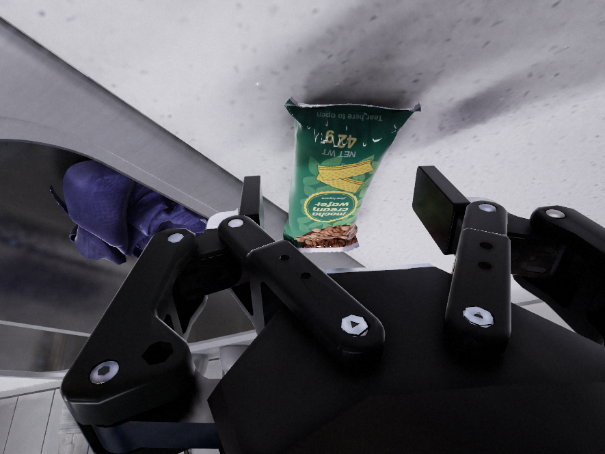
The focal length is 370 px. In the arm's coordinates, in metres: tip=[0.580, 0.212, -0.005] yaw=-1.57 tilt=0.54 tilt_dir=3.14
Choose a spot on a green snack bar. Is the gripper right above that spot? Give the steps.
Green snack bar: at (322, 182)
Where the gripper would land: (334, 178)
Error right in the image ≈ -0.005 m
Error up in the image ≈ -0.004 m
Image right, in the arm's axes = (cos(yaw), sin(yaw)) = (cos(-1.57), sin(-1.57)) = (0.001, -1.000)
Image up, in the arm's axes = (-sin(yaw), cos(yaw)) = (1.000, 0.001)
Move = error right × image right + error up × image up = -0.005 × (0.001, -1.000) + (-0.004) × (1.000, 0.001) = (-0.004, 0.005) m
Goal = tip + move = (0.580, 0.212) + (-0.004, 0.005) = (0.576, 0.217) m
Distance to move = √((-0.004)² + 0.005²) = 0.006 m
Lined up (within 0.02 m)? 0.006 < 0.02, so yes
